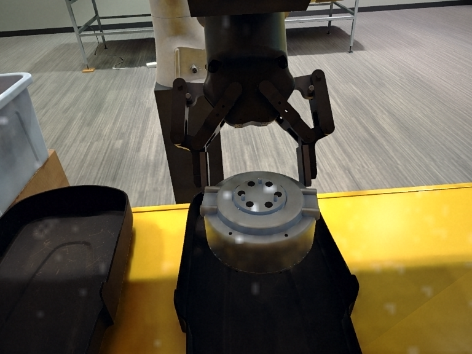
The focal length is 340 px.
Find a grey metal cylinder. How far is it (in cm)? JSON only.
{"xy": [254, 217], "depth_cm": 26.4}
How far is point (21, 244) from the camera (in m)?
0.378
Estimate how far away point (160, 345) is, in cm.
29.3
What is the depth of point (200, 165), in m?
0.304
